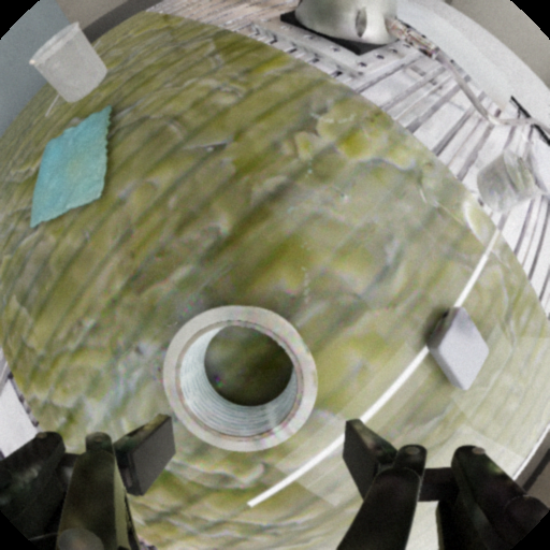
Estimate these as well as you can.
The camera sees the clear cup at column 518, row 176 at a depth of 5.7 in.
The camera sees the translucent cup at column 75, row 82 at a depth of 8.4 in.
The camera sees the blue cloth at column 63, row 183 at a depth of 8.7 in.
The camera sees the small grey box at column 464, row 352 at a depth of 6.7 in.
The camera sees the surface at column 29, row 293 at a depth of 8.2 in.
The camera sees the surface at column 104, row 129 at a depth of 8.9 in.
